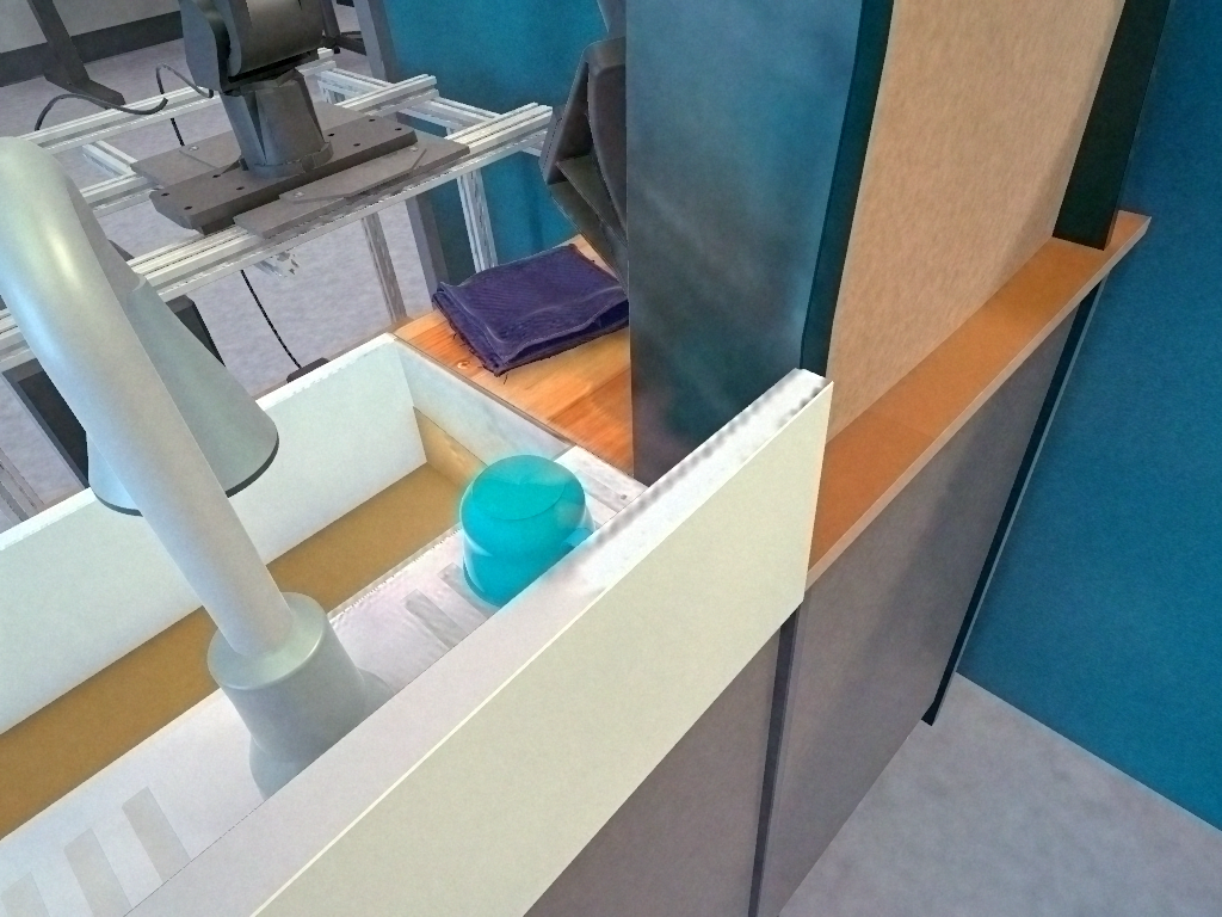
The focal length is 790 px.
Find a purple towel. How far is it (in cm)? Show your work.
Pixel: (580, 291)
Opposite edges: (453, 335), (611, 275)
Span in pixels = sqrt((611 - 453)^2 + (335 - 275)^2) = 169 px
Actual span ≈ 10.5 cm
Distance = focal length * actual span / span in pixels = 790 * 10.5 / 169 = 49.1 cm
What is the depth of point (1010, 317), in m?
0.433
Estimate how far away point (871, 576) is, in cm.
41.0
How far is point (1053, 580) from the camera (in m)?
0.709
